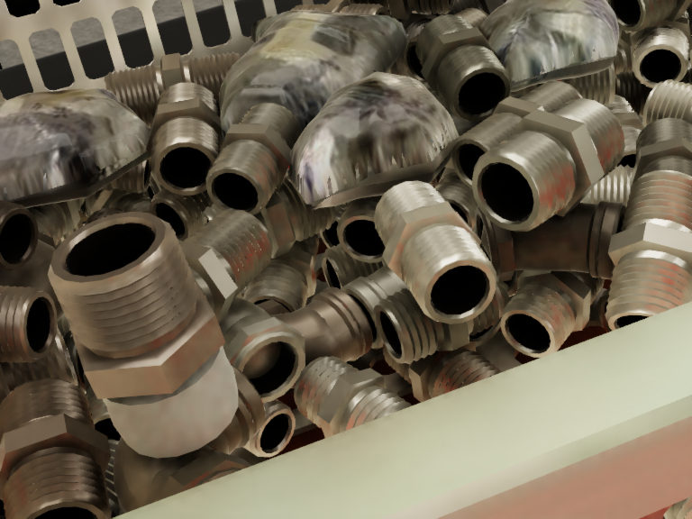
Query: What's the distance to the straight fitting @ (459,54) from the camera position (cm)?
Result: 28.9 cm.
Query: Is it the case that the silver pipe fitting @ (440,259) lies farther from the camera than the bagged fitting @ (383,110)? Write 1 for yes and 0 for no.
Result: 0
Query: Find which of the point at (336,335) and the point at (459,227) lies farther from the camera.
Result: The point at (336,335).
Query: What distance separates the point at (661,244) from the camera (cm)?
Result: 23.1 cm.
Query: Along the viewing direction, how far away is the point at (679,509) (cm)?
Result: 20.8 cm.
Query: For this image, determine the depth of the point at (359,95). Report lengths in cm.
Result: 26.7 cm.
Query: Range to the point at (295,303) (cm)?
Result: 28.3 cm.
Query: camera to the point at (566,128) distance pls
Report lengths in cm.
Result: 23.7 cm.
